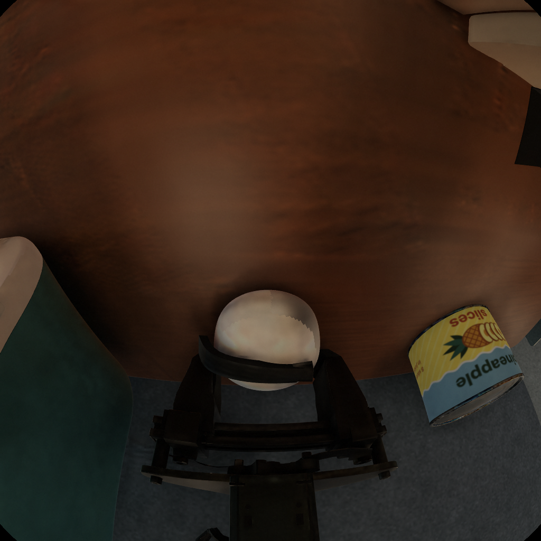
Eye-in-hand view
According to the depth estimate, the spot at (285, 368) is 9.1 cm from the camera.
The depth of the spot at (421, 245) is 8.9 cm.
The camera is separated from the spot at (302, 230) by 8.5 cm.
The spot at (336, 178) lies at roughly 7.2 cm from the camera.
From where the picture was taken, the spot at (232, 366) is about 8.8 cm away.
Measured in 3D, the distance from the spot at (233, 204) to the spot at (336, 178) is 3.3 cm.
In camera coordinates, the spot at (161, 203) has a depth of 7.6 cm.
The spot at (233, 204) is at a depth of 7.8 cm.
